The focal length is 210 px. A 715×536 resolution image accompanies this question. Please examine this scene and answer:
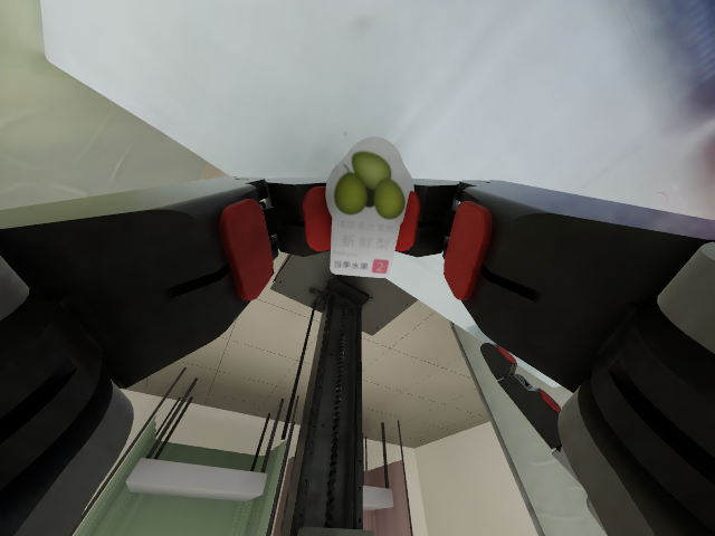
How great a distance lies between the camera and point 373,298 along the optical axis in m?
0.84

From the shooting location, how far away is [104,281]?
44mm

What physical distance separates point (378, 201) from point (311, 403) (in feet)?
1.72

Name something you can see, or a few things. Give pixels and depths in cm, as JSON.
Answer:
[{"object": "pear sticker", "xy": [383, 176], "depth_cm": 9.9}]

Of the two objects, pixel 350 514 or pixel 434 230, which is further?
pixel 350 514

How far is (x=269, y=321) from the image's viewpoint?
1.57 meters

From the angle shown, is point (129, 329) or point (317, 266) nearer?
point (129, 329)

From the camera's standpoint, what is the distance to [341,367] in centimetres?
58.0

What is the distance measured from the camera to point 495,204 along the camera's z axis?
0.06 metres

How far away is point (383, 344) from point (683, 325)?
1.82m

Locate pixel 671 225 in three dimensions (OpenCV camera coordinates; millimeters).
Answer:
(60, -8, 40)

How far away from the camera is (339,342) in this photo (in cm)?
67.8

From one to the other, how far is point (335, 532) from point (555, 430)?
36.7cm

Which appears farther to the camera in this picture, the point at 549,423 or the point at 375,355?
the point at 375,355

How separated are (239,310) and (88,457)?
0.133 ft

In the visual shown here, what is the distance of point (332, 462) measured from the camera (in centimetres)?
42.3

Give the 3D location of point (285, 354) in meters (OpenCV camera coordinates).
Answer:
(-0.637, 0.766, 1.840)

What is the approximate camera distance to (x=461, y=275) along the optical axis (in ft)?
0.25
